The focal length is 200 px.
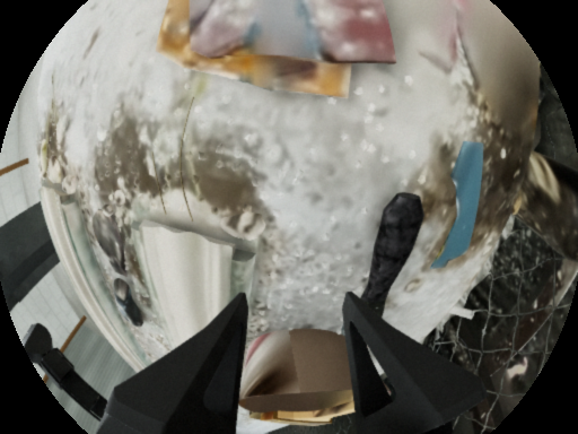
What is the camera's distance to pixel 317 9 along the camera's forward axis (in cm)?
7.2

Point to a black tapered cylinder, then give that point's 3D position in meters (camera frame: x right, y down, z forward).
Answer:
(397, 226), at (0.069, 0.006, 0.116)

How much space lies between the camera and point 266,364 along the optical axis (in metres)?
0.158

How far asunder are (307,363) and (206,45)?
247 millimetres

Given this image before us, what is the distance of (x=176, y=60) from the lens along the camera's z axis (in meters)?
0.089

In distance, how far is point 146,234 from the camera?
134mm

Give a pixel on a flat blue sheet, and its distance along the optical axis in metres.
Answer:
(462, 227), 0.137 metres

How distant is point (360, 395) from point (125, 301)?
0.253 metres

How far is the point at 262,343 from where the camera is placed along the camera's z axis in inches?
7.50

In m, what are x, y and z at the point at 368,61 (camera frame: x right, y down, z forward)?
(0.045, -0.089, 0.086)

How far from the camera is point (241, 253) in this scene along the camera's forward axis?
5.80 inches

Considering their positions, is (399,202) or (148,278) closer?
(399,202)

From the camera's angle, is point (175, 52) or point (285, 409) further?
point (285, 409)

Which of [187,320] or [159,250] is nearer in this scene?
[159,250]

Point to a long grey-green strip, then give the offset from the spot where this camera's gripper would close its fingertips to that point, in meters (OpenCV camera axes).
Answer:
(71, 223), offset (-0.244, -0.036, 0.035)

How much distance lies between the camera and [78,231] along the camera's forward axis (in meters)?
0.143

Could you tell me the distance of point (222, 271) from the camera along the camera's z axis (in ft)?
0.471

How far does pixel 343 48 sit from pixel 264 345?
25.7 cm

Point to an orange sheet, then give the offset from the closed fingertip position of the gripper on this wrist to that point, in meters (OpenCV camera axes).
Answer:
(291, 71), offset (-0.002, -0.126, -0.002)

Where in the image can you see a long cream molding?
(77, 276)

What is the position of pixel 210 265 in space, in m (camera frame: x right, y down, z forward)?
(-0.059, 0.036, 0.143)

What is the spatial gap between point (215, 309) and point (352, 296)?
13.5cm
